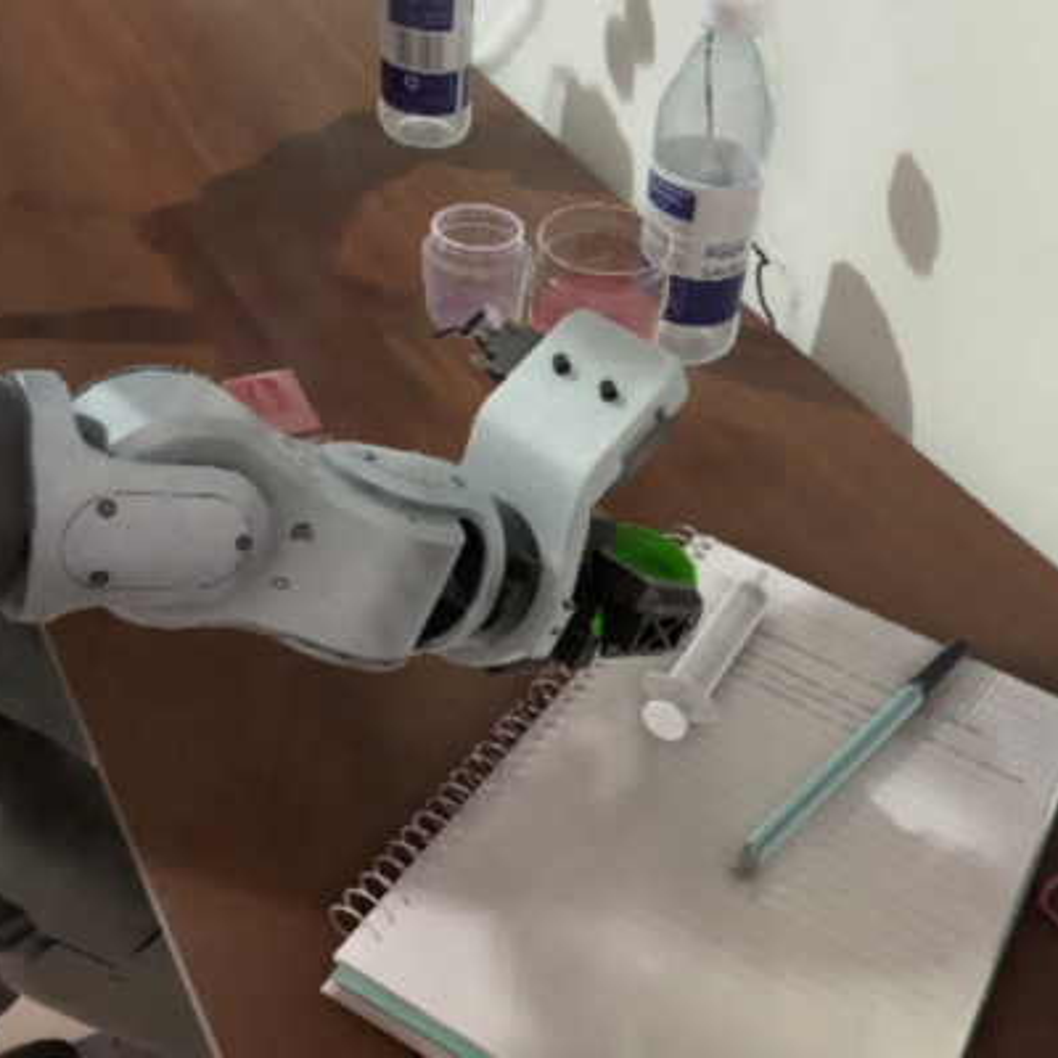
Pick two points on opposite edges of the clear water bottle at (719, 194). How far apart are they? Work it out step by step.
True span ~ 6.3 cm
Edge pixels: (648, 185), (761, 200)
Span in pixels = sqrt((761 - 648)**2 + (200 - 185)**2) = 114 px
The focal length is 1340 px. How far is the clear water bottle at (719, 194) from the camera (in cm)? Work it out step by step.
Distance from the camera = focal length * true span / span in pixels = 1340 * 6.3 / 114 = 74.1 cm
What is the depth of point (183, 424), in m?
0.32
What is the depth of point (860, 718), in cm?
57.7
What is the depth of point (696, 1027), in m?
0.46
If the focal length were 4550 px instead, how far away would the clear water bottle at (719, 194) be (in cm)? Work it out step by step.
Distance from the camera = focal length * true span / span in pixels = 4550 * 6.3 / 114 = 251.4 cm
